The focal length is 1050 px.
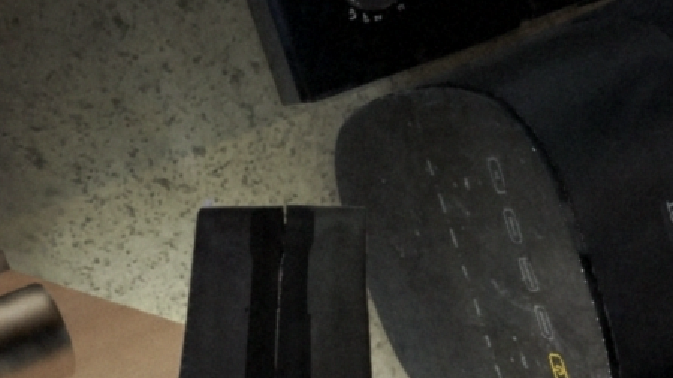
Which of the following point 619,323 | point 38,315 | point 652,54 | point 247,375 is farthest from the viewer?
point 652,54

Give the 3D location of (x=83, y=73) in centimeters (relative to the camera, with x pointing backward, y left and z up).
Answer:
(-75.9, 18.2, 8.2)

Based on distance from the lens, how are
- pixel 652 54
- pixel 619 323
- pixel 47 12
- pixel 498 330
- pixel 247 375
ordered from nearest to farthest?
pixel 247 375
pixel 619 323
pixel 652 54
pixel 498 330
pixel 47 12

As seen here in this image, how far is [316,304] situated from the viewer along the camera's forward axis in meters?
0.081

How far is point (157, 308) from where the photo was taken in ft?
2.559

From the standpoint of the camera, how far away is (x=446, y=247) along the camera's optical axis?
28.14 inches

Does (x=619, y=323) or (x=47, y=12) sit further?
(x=47, y=12)

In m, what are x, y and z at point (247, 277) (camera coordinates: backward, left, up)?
(-0.083, 0.007, -0.007)

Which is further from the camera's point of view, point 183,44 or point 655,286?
point 183,44

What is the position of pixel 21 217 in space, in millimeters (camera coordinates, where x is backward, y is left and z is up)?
(-737, 220, -20)

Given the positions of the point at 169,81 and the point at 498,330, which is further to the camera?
the point at 169,81

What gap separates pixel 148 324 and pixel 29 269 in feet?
1.665

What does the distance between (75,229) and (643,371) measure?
0.400m

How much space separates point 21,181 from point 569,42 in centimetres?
38.4

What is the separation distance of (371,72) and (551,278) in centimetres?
19.3

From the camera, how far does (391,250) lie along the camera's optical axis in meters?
0.779

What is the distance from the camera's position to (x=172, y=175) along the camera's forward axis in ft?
2.583

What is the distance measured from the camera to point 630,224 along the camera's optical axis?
0.618 metres

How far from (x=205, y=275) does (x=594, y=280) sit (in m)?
0.548

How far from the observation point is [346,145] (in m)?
0.780

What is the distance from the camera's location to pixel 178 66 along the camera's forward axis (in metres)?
0.791

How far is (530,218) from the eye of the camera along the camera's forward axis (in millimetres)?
627

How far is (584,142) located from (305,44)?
0.205m
